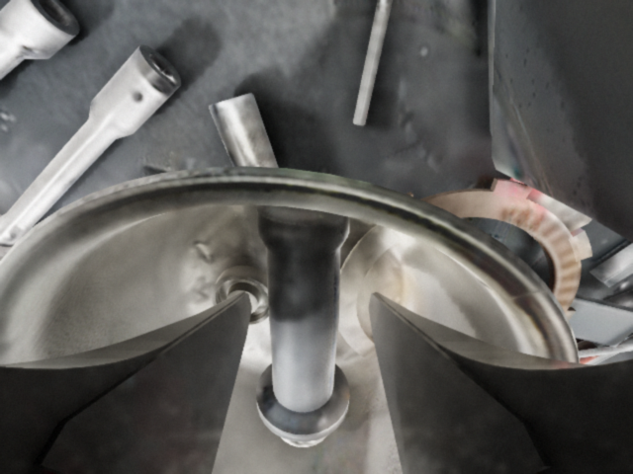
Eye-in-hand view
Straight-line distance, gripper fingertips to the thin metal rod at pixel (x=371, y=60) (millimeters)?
102 mm

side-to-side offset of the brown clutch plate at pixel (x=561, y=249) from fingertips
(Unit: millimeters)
Right: 114 mm

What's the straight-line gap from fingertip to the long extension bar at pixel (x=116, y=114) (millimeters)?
109 mm

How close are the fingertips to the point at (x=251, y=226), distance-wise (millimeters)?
43 mm

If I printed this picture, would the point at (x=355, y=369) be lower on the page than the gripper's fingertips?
Yes

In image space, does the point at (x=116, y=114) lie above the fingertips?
Yes

